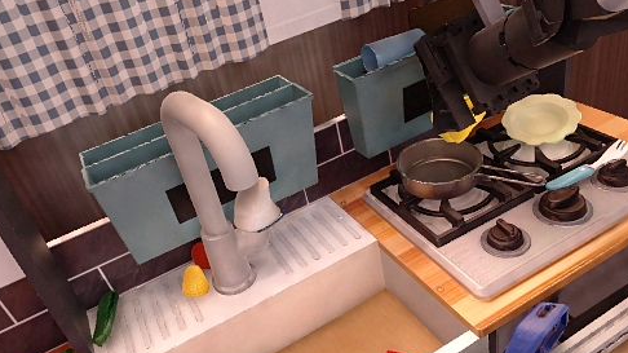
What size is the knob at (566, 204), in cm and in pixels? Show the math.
Real size: about 4.7 cm
Edges: (540, 212), (585, 199)
Size in pixels = sqrt((585 - 540)^2 + (212 - 199)^2) = 47 px
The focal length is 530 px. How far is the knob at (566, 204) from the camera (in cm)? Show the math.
Distance = focal length * real size / size in pixels = 530 * 4.7 / 47 = 53.0 cm
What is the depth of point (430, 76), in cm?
54.2
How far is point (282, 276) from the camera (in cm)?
58.7
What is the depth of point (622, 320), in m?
0.437
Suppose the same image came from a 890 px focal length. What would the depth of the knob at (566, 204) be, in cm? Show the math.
Distance = focal length * real size / size in pixels = 890 * 4.7 / 47 = 89.0 cm
